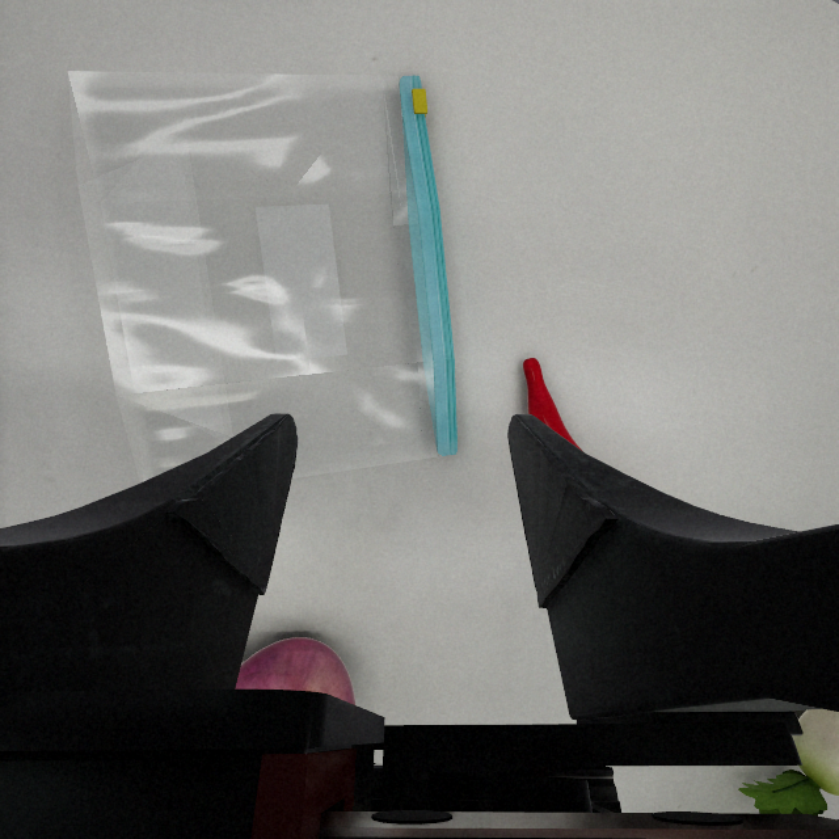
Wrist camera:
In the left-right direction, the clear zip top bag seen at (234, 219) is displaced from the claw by 9 centimeters to the left.
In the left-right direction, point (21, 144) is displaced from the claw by 21 centimeters to the left.
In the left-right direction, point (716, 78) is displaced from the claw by 22 centimeters to the right.
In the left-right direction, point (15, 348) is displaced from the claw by 22 centimeters to the left.
